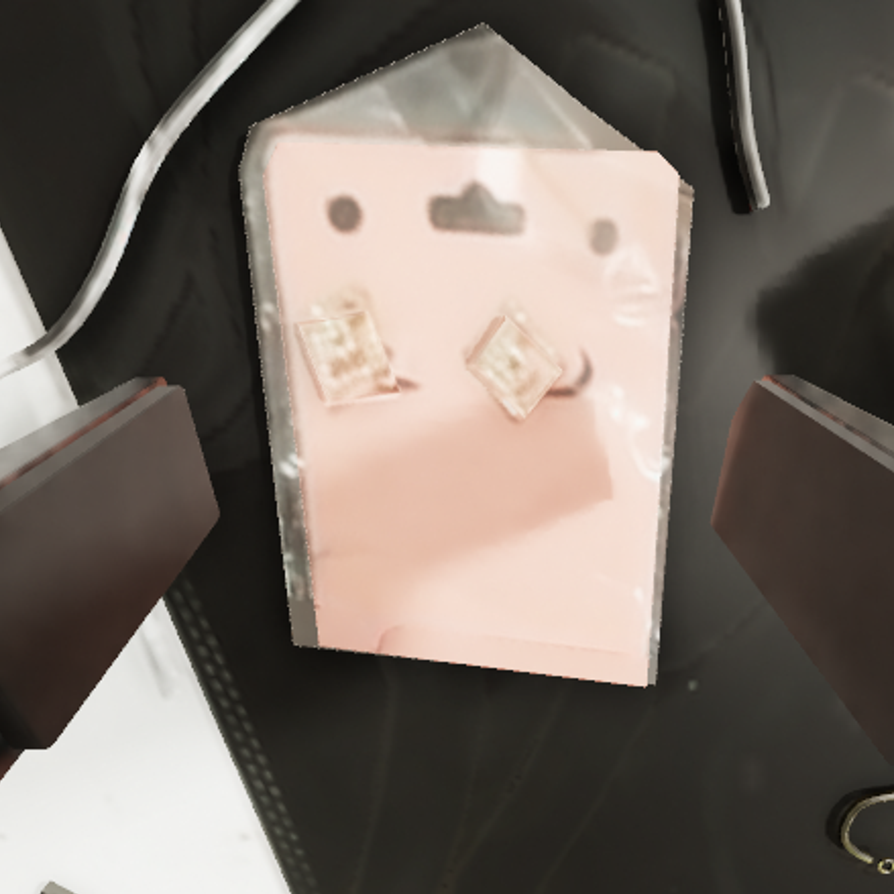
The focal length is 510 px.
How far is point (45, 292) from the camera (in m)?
0.10
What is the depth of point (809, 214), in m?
0.10
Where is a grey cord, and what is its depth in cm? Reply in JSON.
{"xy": [58, 332], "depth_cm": 9.7}
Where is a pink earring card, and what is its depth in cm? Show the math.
Location: (457, 174)
Edges: (429, 659), (478, 26)
Size in pixels = √((478 - 429)² + (659 - 26)²) = 635 px
Real size ≈ 11.9 cm
Depth = focal length × real size / size in pixels = 510 × 11.9 / 635 = 9.6 cm
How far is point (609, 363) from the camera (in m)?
0.10
